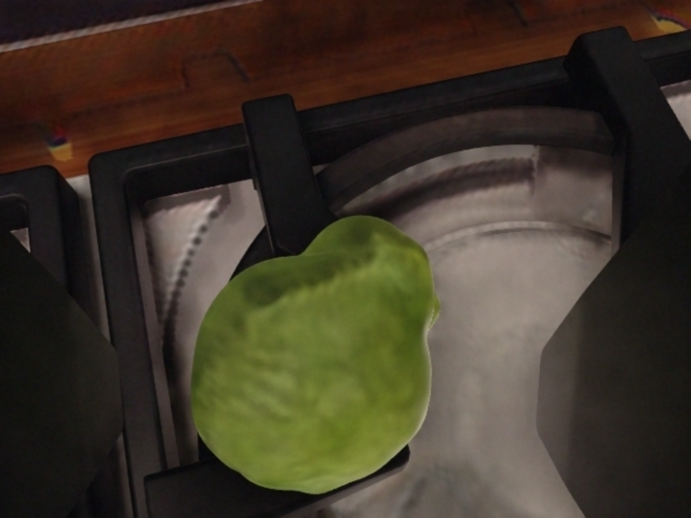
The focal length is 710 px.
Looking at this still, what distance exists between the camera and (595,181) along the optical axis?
14.2 cm

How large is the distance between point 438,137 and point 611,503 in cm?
7.6

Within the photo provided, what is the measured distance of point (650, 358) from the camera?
6.2 cm

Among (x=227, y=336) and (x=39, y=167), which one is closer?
(x=227, y=336)

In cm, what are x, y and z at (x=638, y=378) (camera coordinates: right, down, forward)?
(2.7, 1.1, 6.5)

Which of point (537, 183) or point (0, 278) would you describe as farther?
point (537, 183)

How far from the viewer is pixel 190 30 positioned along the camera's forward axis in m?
0.175

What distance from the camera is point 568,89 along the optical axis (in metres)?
0.142

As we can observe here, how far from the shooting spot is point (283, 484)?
3.34 inches

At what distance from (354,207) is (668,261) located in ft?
0.281

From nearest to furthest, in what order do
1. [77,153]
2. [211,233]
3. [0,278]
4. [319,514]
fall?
[0,278] → [319,514] → [211,233] → [77,153]

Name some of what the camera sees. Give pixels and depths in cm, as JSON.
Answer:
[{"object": "green vegetable", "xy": [288, 394], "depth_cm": 7.6}]

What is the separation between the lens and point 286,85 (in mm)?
168

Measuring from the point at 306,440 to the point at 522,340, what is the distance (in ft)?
0.182

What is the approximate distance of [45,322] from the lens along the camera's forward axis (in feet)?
0.237

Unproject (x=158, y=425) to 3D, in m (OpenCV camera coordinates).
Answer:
(-0.030, 0.026, 0.112)

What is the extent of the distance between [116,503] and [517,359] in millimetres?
70

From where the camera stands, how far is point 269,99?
12.8cm
